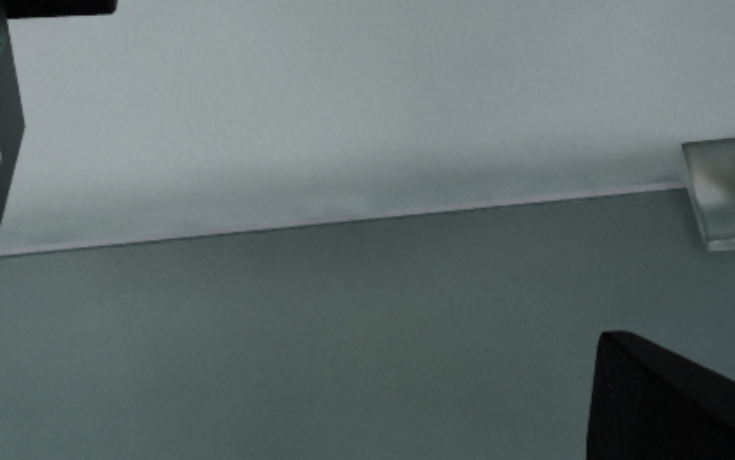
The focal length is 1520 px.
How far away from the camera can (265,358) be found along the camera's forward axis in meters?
0.673

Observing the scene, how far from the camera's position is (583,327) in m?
0.669

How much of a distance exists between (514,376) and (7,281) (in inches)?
9.96

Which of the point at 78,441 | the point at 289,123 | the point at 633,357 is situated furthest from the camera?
the point at 289,123

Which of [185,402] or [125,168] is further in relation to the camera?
[125,168]

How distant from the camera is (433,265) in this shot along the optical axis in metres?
0.709

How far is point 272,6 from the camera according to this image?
26.80 inches

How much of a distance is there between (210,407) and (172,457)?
31 mm

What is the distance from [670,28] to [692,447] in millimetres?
605

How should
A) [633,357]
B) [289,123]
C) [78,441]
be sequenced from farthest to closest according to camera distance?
[289,123] → [78,441] → [633,357]

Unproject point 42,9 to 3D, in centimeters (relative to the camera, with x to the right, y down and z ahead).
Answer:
(-6.6, -4.5, 30.6)

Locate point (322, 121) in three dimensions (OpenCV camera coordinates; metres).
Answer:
(-0.021, -0.051, 0.722)

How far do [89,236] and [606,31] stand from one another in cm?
27.4

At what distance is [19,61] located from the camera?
0.696 meters

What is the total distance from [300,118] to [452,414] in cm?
16.8

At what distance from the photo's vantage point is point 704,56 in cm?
70.5

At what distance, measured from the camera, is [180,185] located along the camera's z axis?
745mm

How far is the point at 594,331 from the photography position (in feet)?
2.187

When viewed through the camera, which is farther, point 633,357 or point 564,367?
point 564,367

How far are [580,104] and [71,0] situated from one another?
444mm

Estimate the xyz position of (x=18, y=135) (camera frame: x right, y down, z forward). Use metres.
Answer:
(-0.072, -0.019, 0.311)

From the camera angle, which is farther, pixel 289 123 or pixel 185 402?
pixel 289 123

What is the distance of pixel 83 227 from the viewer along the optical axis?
760mm
